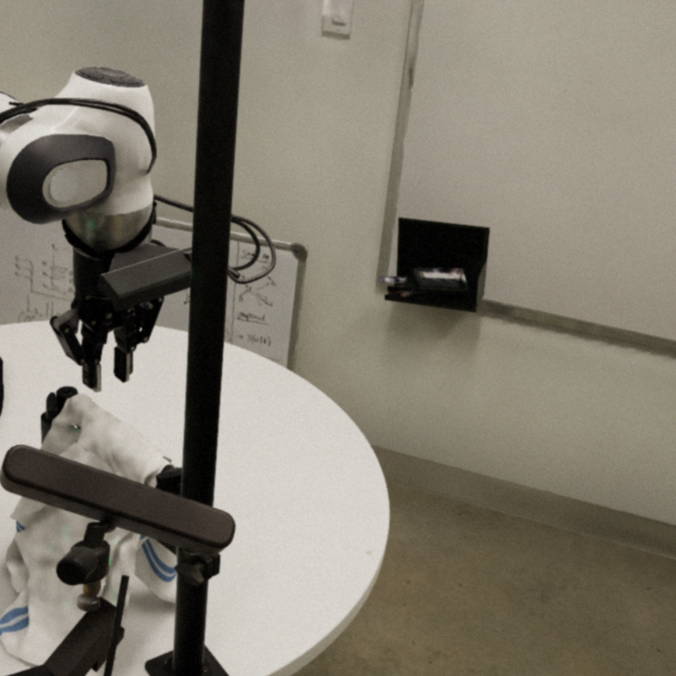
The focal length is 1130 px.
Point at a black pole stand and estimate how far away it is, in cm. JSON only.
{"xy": [216, 55], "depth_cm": 93.8}
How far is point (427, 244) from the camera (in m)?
2.517
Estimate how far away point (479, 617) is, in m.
2.419
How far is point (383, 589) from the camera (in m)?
2.479
